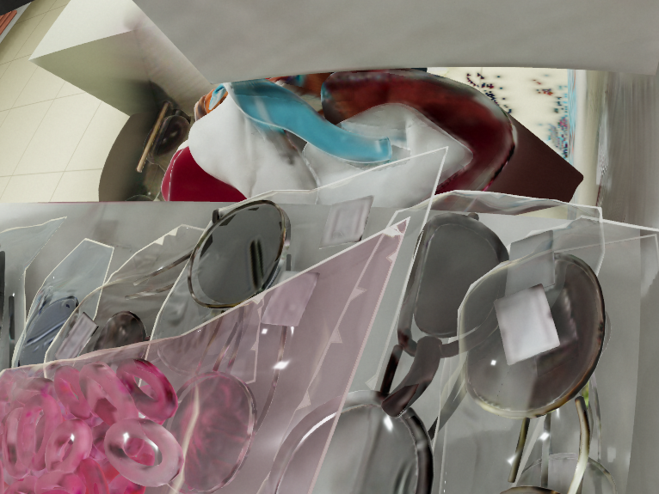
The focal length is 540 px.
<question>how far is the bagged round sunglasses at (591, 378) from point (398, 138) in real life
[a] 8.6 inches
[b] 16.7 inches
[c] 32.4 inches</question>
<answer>a</answer>
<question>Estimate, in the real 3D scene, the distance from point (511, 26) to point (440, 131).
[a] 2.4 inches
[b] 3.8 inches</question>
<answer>b</answer>
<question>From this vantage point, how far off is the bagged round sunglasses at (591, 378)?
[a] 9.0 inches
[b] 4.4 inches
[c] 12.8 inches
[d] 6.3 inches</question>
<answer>b</answer>
